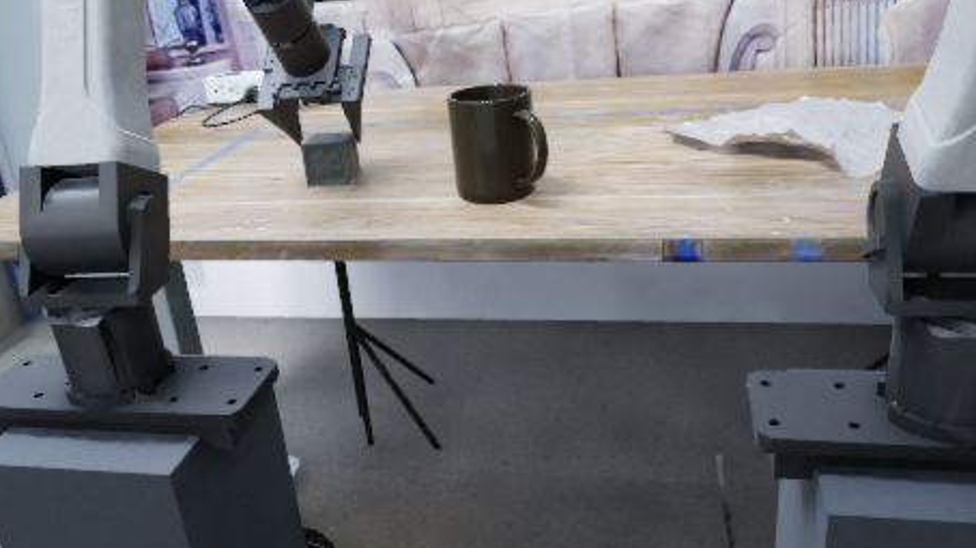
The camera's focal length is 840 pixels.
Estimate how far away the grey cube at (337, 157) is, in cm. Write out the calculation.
Actual size ≈ 6.7 cm
Edges: (303, 161), (358, 156)
Size in pixels = sqrt((358 - 303)^2 + (161 - 156)^2) = 55 px
Depth = focal length * actual size / size in pixels = 840 * 6.7 / 55 = 102.3 cm
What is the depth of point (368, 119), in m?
1.307
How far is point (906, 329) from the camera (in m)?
0.426
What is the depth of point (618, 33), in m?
1.411
